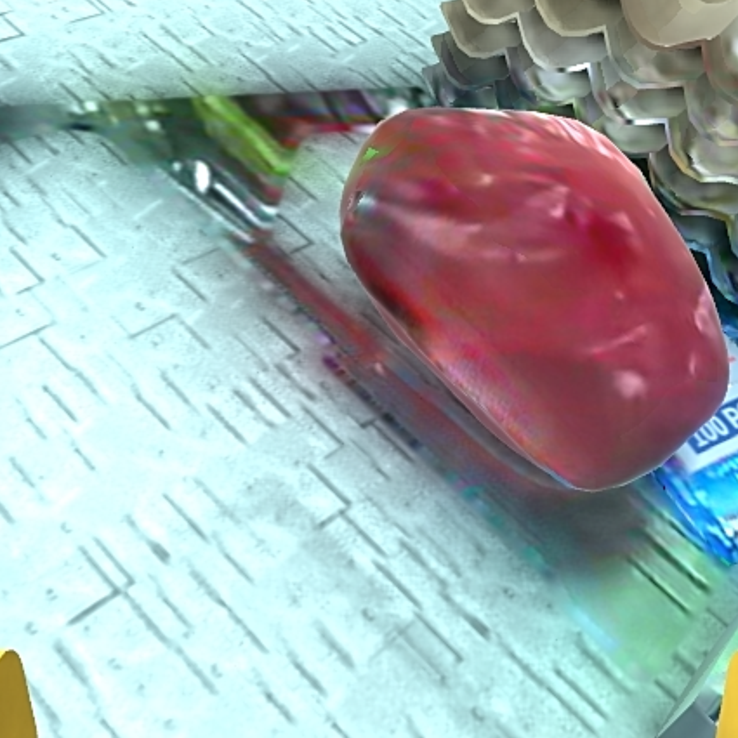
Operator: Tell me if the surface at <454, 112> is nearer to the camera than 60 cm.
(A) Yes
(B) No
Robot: A
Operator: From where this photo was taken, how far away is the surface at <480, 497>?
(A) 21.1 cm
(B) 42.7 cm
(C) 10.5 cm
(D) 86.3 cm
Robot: B
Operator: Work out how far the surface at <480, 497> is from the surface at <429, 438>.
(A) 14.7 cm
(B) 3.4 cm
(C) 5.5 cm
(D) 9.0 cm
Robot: B
